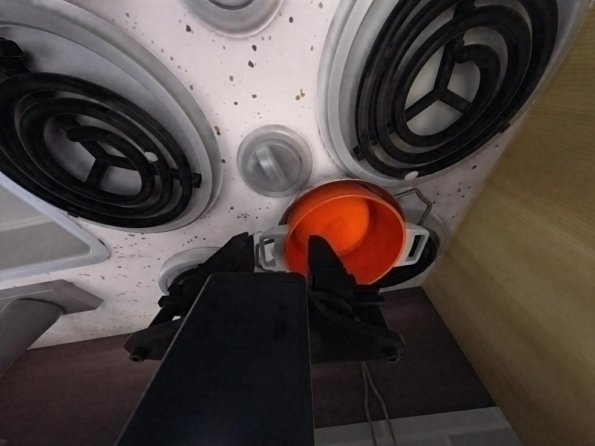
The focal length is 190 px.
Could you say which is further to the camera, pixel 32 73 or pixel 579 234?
pixel 579 234

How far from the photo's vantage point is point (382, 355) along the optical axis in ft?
0.228

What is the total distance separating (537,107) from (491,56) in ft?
0.238

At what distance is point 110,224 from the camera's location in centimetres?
13.6

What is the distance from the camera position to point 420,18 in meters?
0.079

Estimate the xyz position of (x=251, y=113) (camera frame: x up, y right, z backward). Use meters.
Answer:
(0.067, -0.028, -0.113)

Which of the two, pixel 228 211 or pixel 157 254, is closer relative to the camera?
pixel 228 211

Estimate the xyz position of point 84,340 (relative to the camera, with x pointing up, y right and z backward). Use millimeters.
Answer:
(-197, -359, -313)

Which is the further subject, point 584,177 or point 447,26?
point 584,177

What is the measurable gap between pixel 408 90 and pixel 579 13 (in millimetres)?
81

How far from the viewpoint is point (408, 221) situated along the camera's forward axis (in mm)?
173

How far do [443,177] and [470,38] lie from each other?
0.093 meters

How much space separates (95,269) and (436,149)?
33.0 centimetres

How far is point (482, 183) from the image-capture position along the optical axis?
0.166m

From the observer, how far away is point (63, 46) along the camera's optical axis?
0.083 metres

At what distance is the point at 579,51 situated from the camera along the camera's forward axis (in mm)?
102

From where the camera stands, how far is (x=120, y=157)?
11.6 centimetres

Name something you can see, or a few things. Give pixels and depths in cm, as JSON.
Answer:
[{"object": "metal pot", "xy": [383, 191], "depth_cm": 12.5}, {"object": "stove knob", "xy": [279, 169], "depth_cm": 12.2}]
